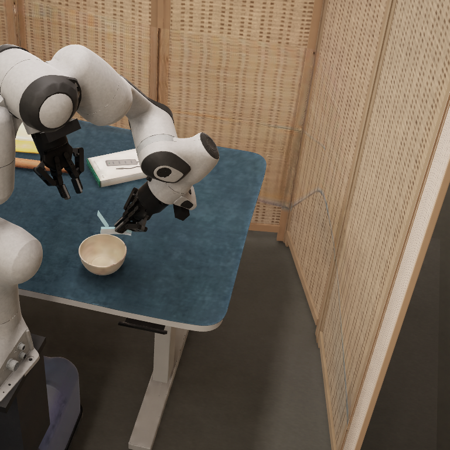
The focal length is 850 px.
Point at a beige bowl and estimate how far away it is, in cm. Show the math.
Location: (105, 249)
Endpoints: (79, 254), (125, 254)
Apparent size = 125 − 79 = 46 px
True size ≈ 11.4 cm
Depth = focal length × true size ÷ apparent size = 850 × 11.4 ÷ 46 = 210.7 cm
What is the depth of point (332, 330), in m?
2.69
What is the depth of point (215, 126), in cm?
296.2
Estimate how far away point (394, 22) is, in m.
2.08
